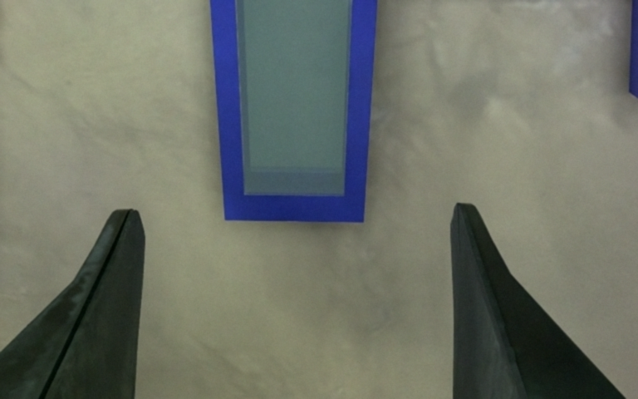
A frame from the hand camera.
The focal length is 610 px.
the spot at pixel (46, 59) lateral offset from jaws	8 centimeters to the left.
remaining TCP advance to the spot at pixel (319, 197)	3 centimeters.
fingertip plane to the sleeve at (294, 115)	4 centimeters.
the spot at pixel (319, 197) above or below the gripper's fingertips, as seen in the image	Above.
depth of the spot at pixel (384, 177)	22 centimeters.
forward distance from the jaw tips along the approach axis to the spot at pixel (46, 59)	6 centimeters.
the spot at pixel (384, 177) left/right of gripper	Right.
